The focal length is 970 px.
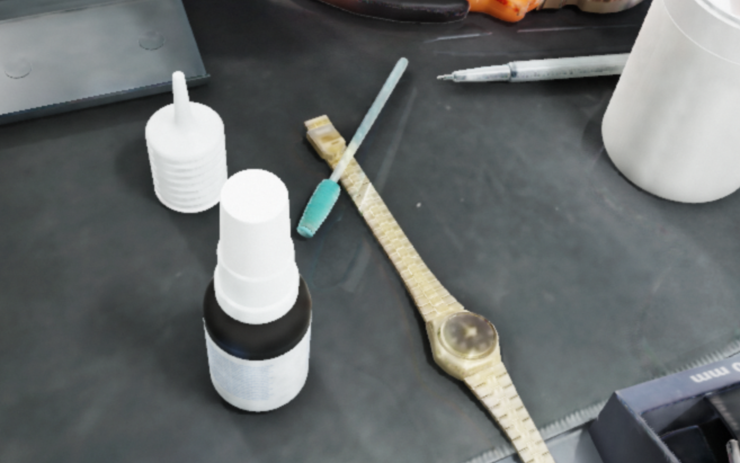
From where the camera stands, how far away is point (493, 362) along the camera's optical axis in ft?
1.120

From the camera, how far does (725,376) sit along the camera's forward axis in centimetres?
31.7

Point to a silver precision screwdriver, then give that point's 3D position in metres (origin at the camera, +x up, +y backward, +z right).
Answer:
[549, 70], at (0.071, -0.425, 0.078)

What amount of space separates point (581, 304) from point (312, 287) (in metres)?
0.102

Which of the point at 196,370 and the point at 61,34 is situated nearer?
the point at 196,370

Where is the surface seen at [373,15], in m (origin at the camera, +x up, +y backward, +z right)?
(0.099, -0.441, 0.002)

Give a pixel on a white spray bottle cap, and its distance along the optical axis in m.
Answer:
(266, 203), 0.253 m

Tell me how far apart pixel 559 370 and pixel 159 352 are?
14.4 centimetres

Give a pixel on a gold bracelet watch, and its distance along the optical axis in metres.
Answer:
[454, 348], 0.341 metres

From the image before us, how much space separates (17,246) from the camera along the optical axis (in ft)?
1.186

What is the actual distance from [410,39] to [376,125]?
0.054 meters

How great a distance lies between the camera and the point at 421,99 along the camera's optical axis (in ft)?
1.376

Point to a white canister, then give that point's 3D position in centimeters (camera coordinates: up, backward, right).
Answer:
[692, 145], at (3.3, -36.9, 12.2)

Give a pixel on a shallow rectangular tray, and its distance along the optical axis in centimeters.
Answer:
(11,63), 40.9 centimeters

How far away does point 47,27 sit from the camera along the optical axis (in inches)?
16.65

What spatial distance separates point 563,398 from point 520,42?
0.177m

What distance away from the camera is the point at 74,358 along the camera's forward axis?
1.108 ft

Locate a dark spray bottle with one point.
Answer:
[269, 310]

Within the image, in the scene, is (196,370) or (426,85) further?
(426,85)

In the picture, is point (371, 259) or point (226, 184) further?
point (371, 259)

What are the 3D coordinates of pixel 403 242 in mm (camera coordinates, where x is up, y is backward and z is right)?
(-4, -373, 13)

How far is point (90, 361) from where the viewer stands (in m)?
0.338

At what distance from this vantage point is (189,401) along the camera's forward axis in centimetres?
33.2
